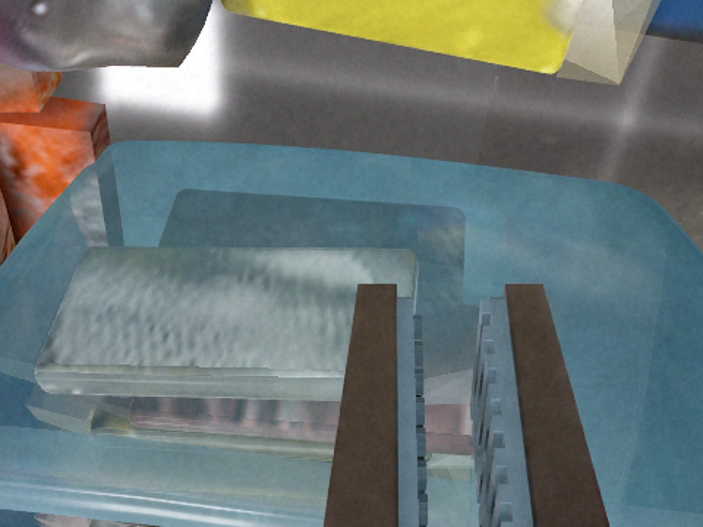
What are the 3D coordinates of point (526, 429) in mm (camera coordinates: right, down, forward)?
(18, 18, 97)

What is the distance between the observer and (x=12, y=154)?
0.213 metres

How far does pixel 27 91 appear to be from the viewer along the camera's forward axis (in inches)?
7.91

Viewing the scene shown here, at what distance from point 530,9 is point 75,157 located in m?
0.107

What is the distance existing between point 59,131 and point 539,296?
0.134m

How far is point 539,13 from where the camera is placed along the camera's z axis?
17.0 centimetres

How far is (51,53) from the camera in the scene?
0.582 feet

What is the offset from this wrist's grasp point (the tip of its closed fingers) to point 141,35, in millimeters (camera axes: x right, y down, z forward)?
(-52, -56, 59)

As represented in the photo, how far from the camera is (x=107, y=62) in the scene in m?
0.183

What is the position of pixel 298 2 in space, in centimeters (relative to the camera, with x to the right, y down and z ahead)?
(-1.0, -5.0, 17.6)

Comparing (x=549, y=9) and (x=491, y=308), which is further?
(x=549, y=9)

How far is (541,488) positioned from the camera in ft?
0.301

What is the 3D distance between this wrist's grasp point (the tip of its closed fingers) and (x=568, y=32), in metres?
0.084

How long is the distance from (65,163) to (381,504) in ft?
0.484

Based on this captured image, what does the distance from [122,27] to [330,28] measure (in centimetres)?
3.9

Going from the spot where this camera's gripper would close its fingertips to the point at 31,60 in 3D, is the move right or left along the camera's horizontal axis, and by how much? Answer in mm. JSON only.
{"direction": "left", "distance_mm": 73}

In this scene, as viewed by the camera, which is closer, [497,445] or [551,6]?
[497,445]

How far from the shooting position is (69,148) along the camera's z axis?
0.690ft

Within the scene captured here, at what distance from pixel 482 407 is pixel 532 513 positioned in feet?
0.067

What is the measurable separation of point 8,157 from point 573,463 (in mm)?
163

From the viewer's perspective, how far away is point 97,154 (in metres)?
0.213

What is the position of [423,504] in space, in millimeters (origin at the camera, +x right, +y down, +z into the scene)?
(7, 25, 94)

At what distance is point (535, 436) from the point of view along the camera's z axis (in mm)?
96

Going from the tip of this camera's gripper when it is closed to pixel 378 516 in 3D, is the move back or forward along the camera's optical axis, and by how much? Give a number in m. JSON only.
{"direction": "back", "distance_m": 0.028}

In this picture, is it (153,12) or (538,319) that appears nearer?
(538,319)
